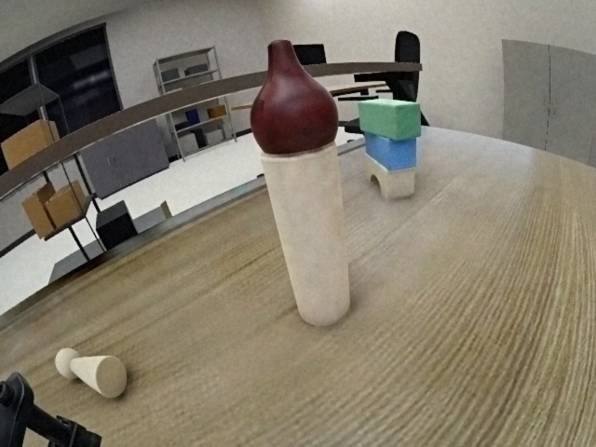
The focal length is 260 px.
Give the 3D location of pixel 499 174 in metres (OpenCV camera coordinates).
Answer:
(0.241, -0.058, 0.241)

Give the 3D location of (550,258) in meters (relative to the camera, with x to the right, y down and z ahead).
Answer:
(0.182, 0.025, 0.123)

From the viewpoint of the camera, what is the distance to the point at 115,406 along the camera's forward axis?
3.60 inches

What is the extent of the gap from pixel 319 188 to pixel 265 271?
102 millimetres

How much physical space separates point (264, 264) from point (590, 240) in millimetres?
282

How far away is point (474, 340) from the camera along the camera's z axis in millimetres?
99

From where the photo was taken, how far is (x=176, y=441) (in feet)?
0.258

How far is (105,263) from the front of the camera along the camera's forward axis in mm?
223

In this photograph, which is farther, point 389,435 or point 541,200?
point 541,200

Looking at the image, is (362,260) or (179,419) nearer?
(179,419)

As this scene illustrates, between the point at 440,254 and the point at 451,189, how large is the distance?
0.108m

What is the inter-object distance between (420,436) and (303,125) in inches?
4.86

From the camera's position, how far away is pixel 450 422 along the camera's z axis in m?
0.070

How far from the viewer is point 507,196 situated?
19.9 centimetres

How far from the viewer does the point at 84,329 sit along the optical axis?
142 millimetres

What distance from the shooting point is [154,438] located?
0.079m

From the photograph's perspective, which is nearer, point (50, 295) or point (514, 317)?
point (514, 317)
